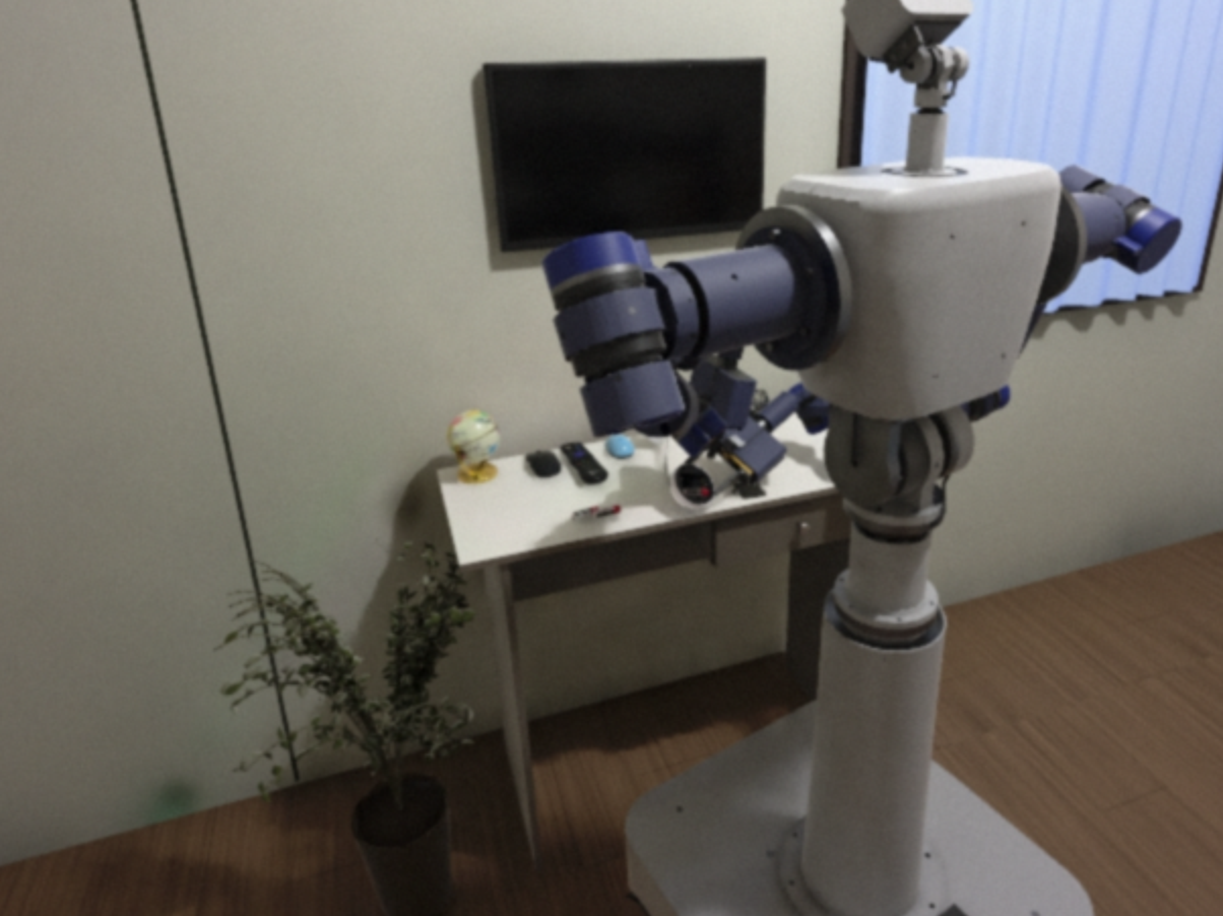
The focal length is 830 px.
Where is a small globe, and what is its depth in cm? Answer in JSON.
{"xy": [462, 433], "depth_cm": 158.5}
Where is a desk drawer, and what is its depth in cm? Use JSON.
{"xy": [815, 518], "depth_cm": 162.3}
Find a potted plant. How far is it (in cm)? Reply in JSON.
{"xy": [411, 829], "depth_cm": 150.9}
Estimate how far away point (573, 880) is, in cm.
165.7
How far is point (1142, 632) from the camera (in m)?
2.328
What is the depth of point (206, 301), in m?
1.483
